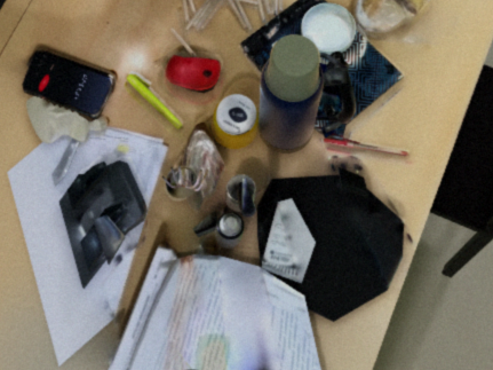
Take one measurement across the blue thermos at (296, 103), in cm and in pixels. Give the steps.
Real size: about 15.3 cm
Edge pixels: (259, 108), (354, 97)
Size in pixels = sqrt((354 - 259)^2 + (108 - 97)^2) = 96 px
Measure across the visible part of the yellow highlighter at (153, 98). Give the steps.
Real size: about 13.4 cm
Edge pixels: (129, 74), (181, 126)
Size in pixels = sqrt((181 - 129)^2 + (126 - 74)^2) = 74 px
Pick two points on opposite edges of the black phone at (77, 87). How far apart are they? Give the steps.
Real size: about 15.9 cm
Edge pixels: (28, 68), (108, 99)
Size in pixels = sqrt((108 - 28)^2 + (99 - 68)^2) = 86 px
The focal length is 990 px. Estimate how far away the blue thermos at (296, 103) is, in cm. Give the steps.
Distance = focal length * real size / size in pixels = 990 * 15.3 / 96 = 157.8 cm
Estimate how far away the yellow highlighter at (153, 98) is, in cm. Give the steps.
Distance = focal length * real size / size in pixels = 990 * 13.4 / 74 = 179.3 cm
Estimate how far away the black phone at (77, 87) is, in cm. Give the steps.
Distance = focal length * real size / size in pixels = 990 * 15.9 / 86 = 183.0 cm
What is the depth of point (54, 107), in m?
1.737
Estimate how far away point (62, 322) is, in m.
1.603
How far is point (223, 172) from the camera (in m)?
1.697
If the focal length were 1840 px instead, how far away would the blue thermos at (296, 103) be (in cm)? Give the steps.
Distance = focal length * real size / size in pixels = 1840 * 15.3 / 96 = 293.2 cm
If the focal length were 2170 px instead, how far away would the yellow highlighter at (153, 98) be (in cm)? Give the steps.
Distance = focal length * real size / size in pixels = 2170 * 13.4 / 74 = 392.9 cm
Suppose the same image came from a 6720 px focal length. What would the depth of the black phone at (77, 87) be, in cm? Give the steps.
Distance = focal length * real size / size in pixels = 6720 * 15.9 / 86 = 1242.4 cm
